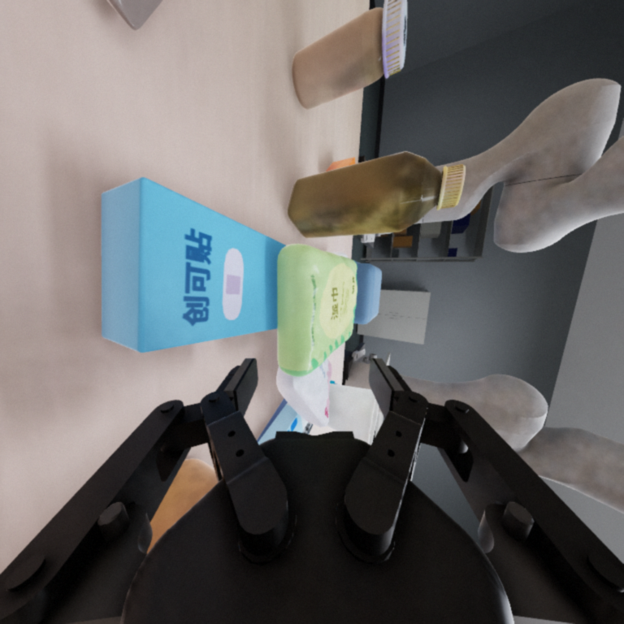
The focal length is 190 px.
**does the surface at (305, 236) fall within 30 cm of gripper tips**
Yes

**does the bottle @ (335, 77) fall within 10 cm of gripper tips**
No

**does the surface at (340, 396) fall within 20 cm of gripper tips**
Yes

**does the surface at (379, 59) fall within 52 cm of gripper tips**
Yes

